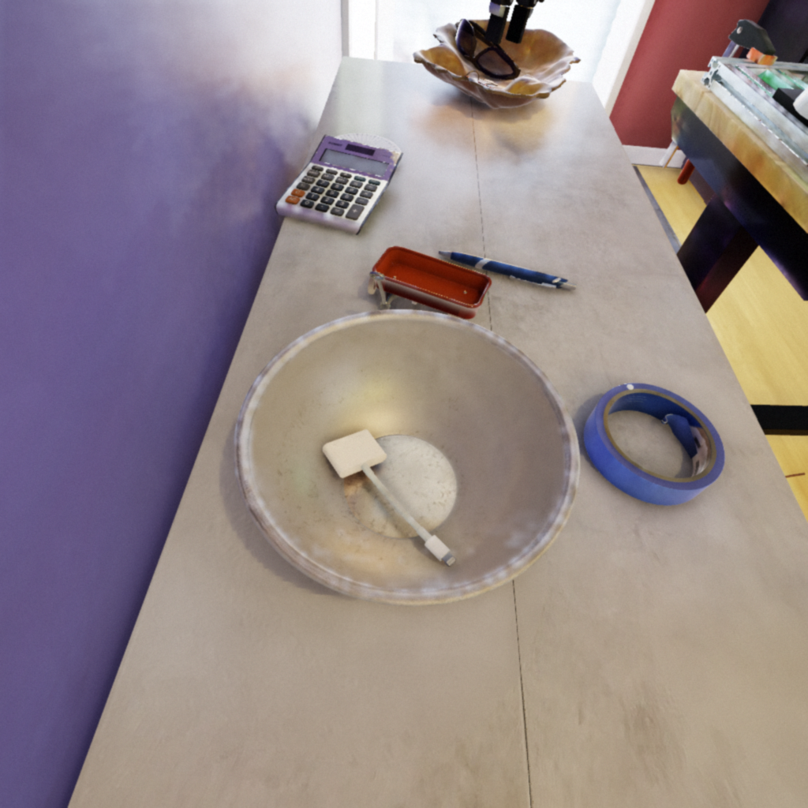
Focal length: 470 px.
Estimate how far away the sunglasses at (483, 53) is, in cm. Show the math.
Actual size ~ 12.3 cm
Edges: (457, 26), (508, 79)
Apparent size = sqrt((508 - 457)**2 + (79 - 26)**2) = 74 px
Depth = focal length * actual size / apparent size = 470 * 12.3 / 74 = 78.1 cm
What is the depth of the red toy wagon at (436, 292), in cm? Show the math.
Actual size ~ 9.5 cm
Edges: (371, 271), (479, 307)
Apparent size = sqrt((479 - 371)**2 + (307 - 271)**2) = 114 px
Depth = focal length * actual size / apparent size = 470 * 9.5 / 114 = 39.2 cm
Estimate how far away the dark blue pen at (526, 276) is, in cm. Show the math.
Actual size ~ 14.3 cm
Edges: (438, 253), (575, 289)
Apparent size = sqrt((575 - 438)**2 + (289 - 253)**2) = 142 px
Depth = focal length * actual size / apparent size = 470 * 14.3 / 142 = 47.3 cm
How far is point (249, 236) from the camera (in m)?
0.47
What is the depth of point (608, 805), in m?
0.23
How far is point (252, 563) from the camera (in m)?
0.29
